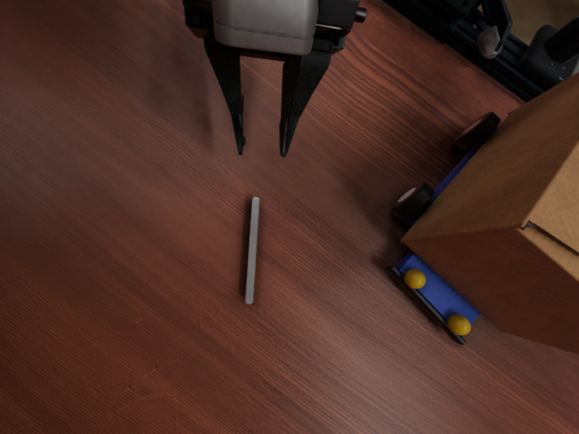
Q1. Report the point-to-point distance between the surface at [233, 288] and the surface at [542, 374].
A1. About 377 mm.

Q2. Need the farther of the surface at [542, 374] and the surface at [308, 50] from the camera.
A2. The surface at [542, 374].

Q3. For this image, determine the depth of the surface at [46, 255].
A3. About 238 mm.

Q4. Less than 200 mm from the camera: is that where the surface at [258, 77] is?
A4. No.

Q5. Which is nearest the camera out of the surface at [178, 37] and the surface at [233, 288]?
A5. The surface at [233, 288].

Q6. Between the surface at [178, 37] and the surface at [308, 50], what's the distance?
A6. About 290 mm.

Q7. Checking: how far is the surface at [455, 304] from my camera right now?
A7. About 254 mm.

